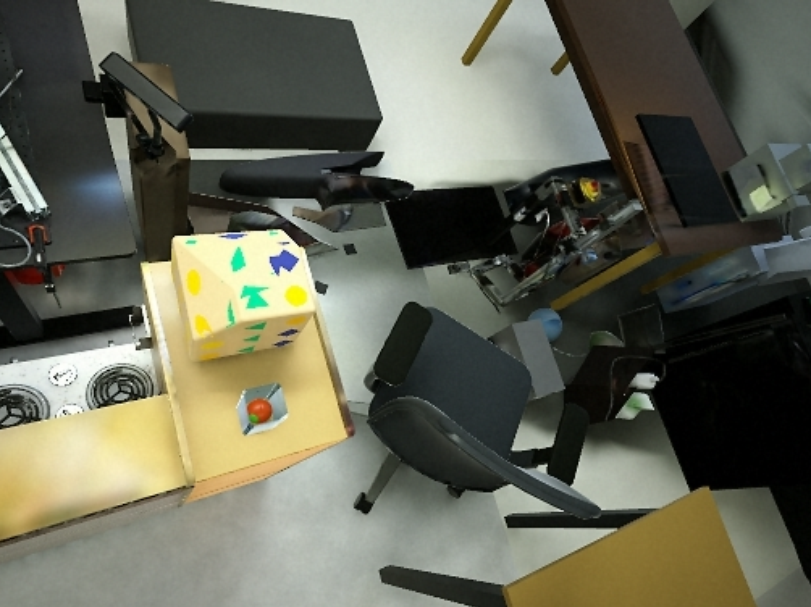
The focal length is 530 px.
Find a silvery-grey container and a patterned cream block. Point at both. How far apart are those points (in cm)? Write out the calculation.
Silvery-grey container: at (280, 410), depth ≈ 85.5 cm
Patterned cream block: at (235, 313), depth ≈ 77.3 cm
Gap in the image plane ≈ 16.2 cm
Depth gap = 85.5 - 77.3 = 8.2 cm
Distance = sqrt(gap in the image plane^2 + depth gap^2) = sqrt(16.2^2 + 8.2^2) = 18.2 cm
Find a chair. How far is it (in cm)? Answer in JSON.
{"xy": [458, 404], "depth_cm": 167.8}
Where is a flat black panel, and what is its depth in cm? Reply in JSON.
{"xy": [433, 223], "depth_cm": 248.8}
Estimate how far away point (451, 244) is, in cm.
249.2
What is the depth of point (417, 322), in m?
1.443
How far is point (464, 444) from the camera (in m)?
1.050
